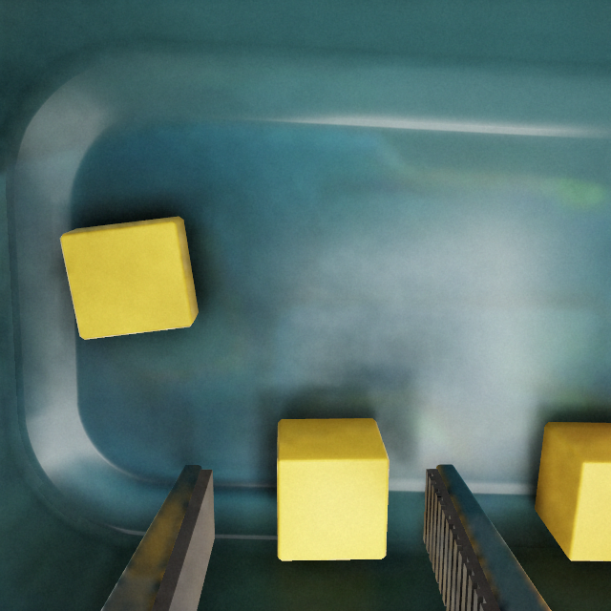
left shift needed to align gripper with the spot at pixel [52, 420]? Yes.
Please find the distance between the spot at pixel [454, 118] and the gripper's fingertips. 0.107 m.
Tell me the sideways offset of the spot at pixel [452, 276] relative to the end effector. 0.038 m right.
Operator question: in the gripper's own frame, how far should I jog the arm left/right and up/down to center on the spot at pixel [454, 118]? 0.036 m right, then 0.100 m up.
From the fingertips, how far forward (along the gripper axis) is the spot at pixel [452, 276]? 0.019 m.
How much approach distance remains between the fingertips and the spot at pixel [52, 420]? 0.014 m.
